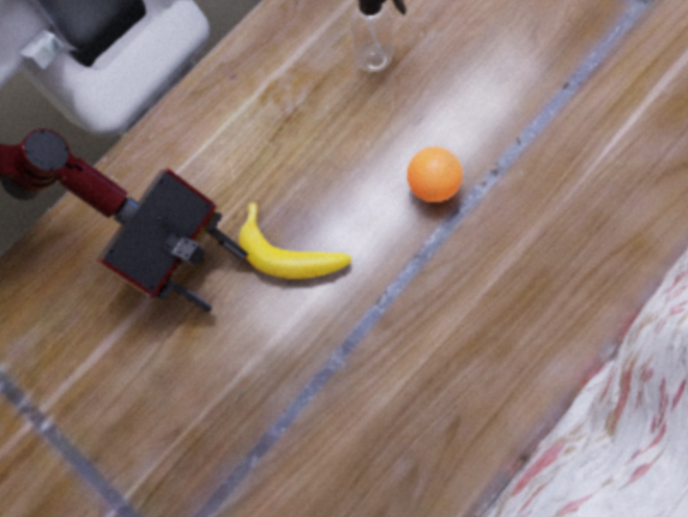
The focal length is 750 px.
the spray bottle at (370, 38) distance from the banana at (283, 262) (mm): 335
Euclidean the orange sphere at (437, 185)–pixel (639, 98) (mm): 337
the banana at (283, 262) camera range (mm): 1010
camera range gap pixel (182, 31) over pixel (656, 255) (mm): 386
the spray bottle at (370, 38) camera range (mm): 1042
distance pixel (449, 213) to pixel (656, 255) (mm): 279
